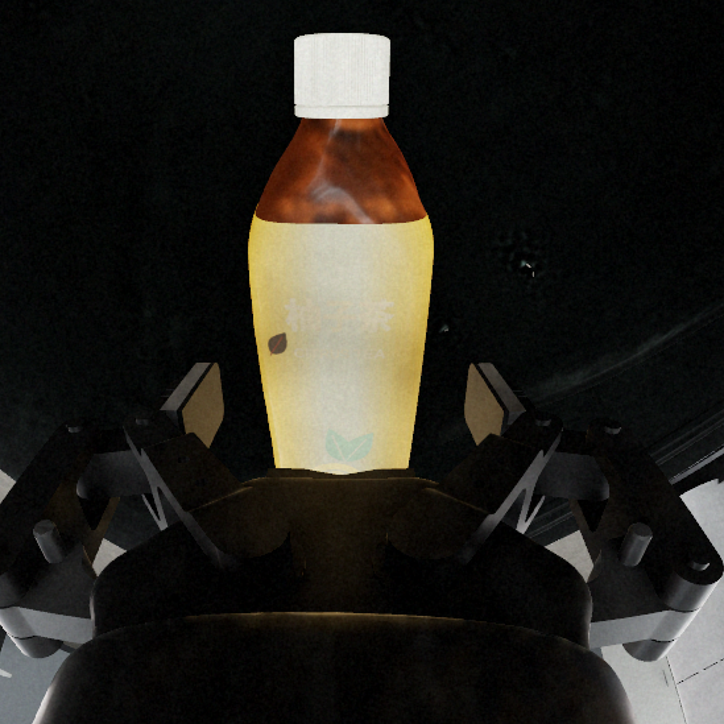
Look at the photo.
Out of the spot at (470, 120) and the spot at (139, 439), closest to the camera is the spot at (139, 439).
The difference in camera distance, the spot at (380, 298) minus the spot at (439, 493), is six centimetres.
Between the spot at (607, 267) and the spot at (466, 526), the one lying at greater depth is the spot at (607, 267).
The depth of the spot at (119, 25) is twelve centimetres.
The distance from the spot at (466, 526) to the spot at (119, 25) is twenty centimetres.
